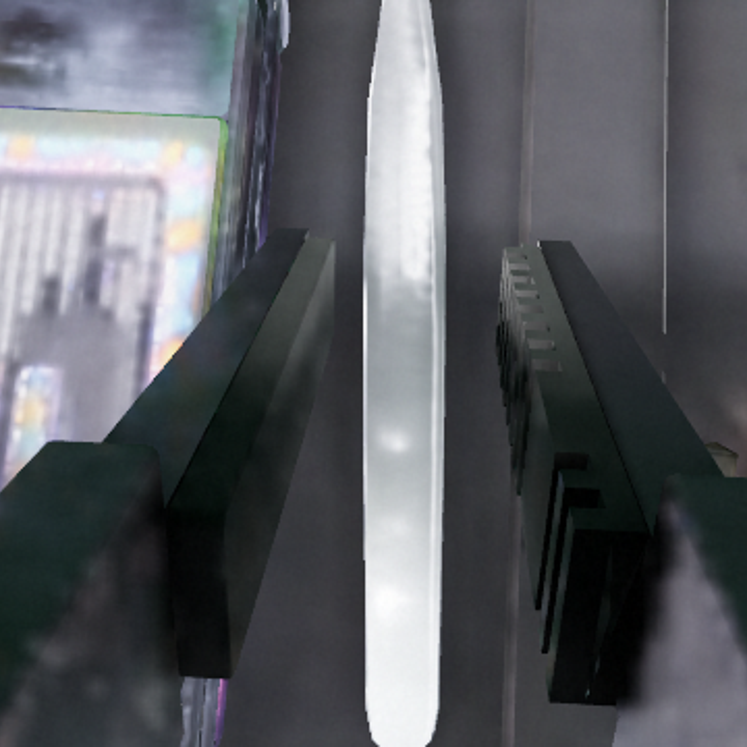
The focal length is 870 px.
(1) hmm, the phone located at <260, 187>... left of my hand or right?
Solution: Left
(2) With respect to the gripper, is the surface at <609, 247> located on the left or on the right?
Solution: Right
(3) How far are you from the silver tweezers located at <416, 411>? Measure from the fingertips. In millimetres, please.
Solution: 33 mm
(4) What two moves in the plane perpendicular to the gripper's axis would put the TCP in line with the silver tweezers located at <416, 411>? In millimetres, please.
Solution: 1 mm to the left, 26 mm down
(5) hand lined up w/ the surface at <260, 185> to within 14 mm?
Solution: No
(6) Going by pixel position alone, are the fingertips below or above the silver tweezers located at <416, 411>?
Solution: Above
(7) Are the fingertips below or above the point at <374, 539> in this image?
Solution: Above
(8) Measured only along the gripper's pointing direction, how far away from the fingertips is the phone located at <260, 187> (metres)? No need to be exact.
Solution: 0.03 m
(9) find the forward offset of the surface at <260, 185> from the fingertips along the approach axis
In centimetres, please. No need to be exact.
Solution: 3 cm
